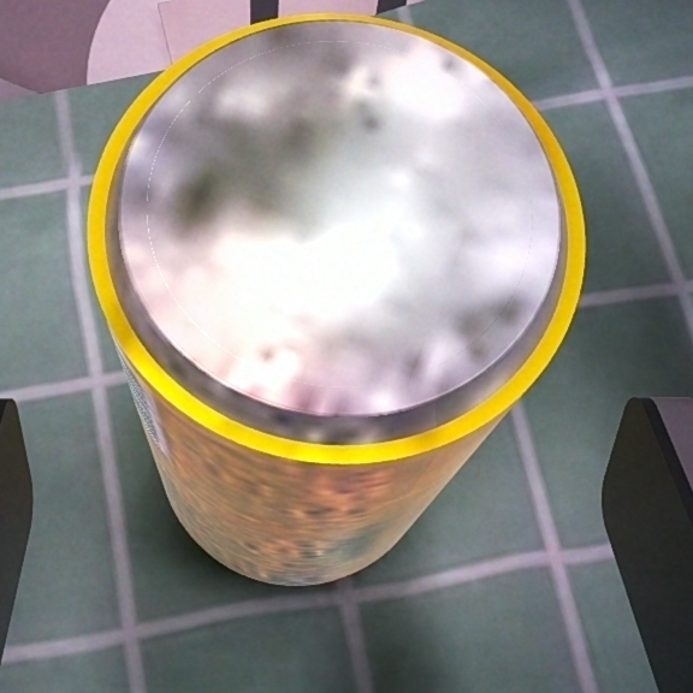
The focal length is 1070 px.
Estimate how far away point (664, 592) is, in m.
0.121
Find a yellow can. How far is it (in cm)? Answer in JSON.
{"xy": [397, 247], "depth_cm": 10.3}
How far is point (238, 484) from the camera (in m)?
0.118
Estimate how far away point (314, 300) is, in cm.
10.1
